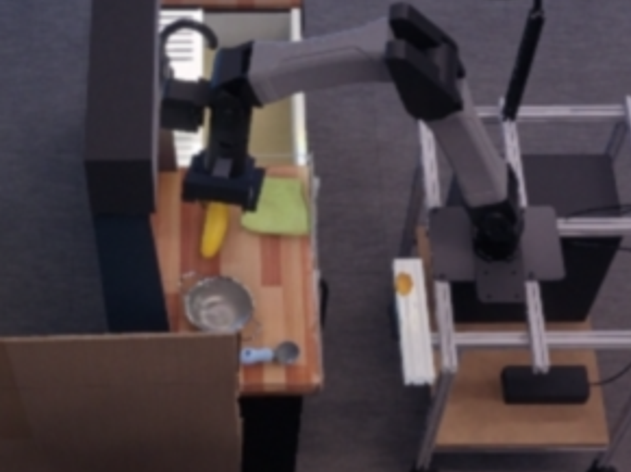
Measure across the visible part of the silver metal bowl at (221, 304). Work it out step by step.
Physical size ≈ 10.0 cm
Opposite edges: (183, 296), (252, 312)
Size in the image = √((252 - 183)² + (312 - 296)²) = 71 px
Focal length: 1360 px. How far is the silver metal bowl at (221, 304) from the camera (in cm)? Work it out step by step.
Depth = focal length × physical size / size in the image = 1360 × 10.0 / 71 = 191.5 cm
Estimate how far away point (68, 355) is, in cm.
168.3
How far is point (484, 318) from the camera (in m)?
2.322
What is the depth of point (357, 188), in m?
2.693
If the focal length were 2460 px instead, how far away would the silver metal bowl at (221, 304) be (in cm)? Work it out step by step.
Depth = focal length × physical size / size in the image = 2460 × 10.0 / 71 = 346.5 cm
